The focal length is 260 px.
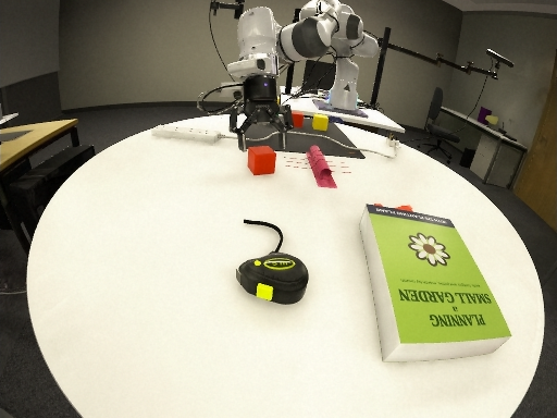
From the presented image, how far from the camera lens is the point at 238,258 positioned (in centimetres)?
35.3

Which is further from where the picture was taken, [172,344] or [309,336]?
[309,336]

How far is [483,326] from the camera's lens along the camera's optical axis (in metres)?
0.220

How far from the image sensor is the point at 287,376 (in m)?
0.220

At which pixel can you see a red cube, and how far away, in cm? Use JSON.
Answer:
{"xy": [265, 166], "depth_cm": 56.2}

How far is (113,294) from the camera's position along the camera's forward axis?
0.268m

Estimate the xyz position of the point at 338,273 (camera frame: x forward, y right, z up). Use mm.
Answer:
(346, 84, -90)

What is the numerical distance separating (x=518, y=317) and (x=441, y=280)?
201 mm

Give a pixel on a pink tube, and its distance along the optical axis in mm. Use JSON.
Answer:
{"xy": [314, 154], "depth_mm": 647}

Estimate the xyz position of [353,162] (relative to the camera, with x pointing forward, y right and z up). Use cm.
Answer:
(69.8, 20.8, 12.9)

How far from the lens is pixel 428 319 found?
232 millimetres

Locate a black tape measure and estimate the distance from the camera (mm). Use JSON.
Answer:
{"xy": [262, 272], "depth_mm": 287}

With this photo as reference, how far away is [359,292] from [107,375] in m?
0.317

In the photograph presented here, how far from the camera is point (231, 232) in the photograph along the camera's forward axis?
39.8 centimetres

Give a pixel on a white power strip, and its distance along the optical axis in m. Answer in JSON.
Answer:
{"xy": [175, 130], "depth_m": 0.736}

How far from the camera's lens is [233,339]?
250mm

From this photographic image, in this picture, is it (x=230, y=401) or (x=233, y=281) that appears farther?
(x=233, y=281)

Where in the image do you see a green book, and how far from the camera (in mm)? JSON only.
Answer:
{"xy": [411, 297], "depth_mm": 259}

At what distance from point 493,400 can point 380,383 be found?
162 mm

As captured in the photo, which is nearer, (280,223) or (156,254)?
(156,254)

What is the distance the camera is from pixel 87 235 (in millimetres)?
345

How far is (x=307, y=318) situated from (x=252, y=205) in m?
0.243
